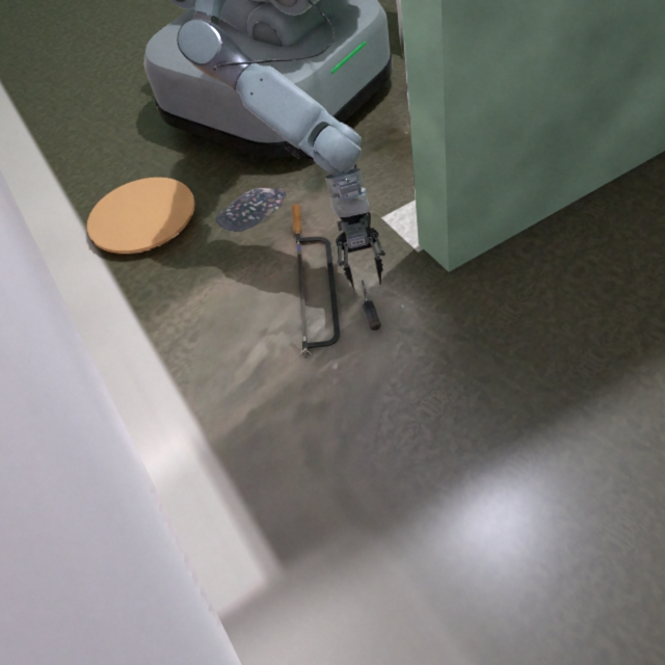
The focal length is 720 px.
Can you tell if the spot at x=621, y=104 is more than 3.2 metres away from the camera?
No
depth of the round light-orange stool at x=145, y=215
About 1.91 metres
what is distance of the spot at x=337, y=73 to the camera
About 1.91 metres
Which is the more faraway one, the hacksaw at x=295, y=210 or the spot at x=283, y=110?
The hacksaw at x=295, y=210
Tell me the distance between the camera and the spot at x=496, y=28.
About 1.28 metres
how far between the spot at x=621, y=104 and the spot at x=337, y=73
About 0.72 metres
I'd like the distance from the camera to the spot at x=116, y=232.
About 1.88 metres
